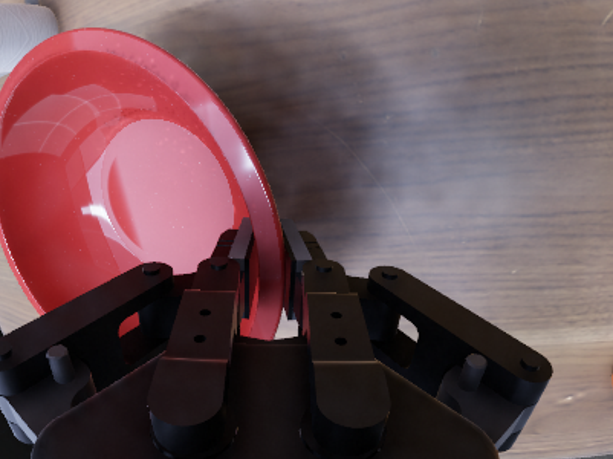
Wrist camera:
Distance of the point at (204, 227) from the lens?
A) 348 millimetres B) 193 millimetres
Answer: B)
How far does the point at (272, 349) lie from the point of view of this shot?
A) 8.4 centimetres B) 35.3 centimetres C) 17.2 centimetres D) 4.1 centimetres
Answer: A)
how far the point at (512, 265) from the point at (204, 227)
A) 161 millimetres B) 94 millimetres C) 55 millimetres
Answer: A)
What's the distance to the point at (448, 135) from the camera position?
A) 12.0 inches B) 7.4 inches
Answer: B)
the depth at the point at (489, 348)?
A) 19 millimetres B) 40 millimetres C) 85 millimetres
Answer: C)
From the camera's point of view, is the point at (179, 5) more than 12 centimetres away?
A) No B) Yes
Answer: B)
